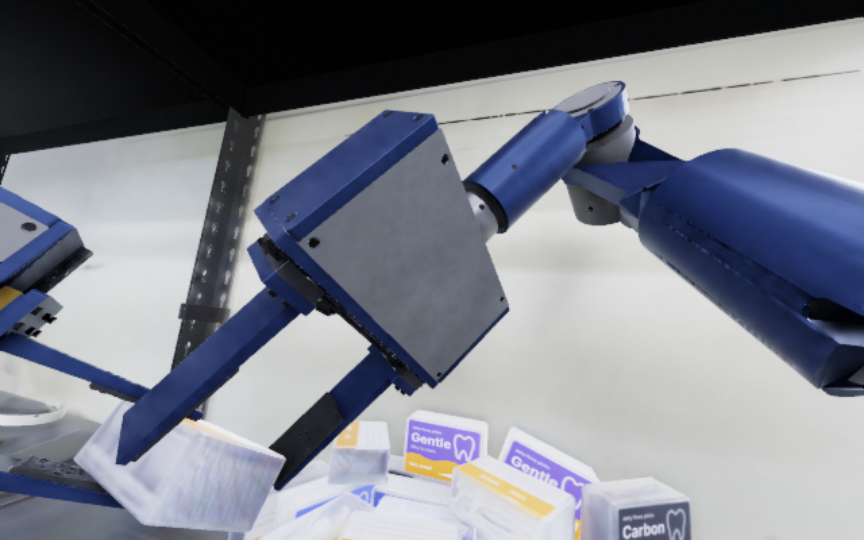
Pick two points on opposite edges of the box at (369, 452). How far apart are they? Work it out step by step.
Actual size ≈ 5.7 cm
Endpoints: (331, 452), (390, 452)
Size in pixels = 390 - 331 = 59 px
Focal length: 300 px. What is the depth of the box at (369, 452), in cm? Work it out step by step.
Distance = focal length * actual size / size in pixels = 300 * 5.7 / 59 = 29.0 cm
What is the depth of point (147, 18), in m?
0.41
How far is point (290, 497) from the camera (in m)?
0.27
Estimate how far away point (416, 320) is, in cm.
17.4
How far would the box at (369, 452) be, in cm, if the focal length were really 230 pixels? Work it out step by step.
Distance = focal length * actual size / size in pixels = 230 * 5.7 / 59 = 22.2 cm
